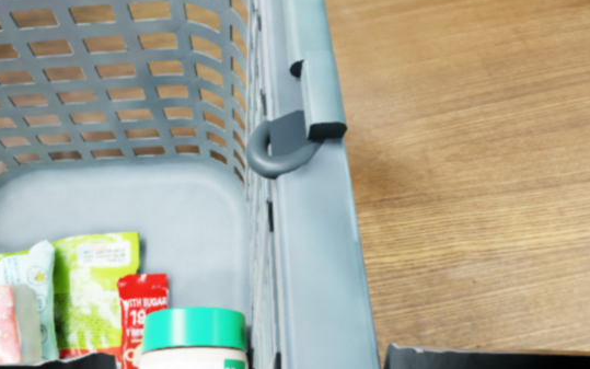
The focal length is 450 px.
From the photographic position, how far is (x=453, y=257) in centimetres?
38.0

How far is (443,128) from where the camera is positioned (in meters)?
0.433

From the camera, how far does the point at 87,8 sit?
0.502 metres

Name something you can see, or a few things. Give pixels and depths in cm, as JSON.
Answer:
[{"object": "grey plastic basket", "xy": [298, 159], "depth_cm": 10.1}]

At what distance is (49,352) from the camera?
28.0 cm

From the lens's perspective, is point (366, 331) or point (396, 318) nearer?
point (366, 331)

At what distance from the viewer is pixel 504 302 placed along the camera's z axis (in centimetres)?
36.6

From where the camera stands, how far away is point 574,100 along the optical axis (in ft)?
1.478

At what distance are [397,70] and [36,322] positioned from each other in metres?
0.384

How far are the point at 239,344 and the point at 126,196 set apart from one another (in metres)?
0.163

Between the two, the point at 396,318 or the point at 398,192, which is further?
the point at 398,192

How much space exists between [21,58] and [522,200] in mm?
398

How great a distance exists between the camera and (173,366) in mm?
252

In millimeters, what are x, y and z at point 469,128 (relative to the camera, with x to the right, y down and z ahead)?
(157, -55, 434)

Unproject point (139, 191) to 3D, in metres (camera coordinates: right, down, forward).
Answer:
(-0.133, 0.004, 0.369)

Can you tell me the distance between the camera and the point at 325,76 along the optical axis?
104 millimetres

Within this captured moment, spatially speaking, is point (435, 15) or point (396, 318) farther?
point (435, 15)

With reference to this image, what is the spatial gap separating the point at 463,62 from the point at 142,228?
353mm
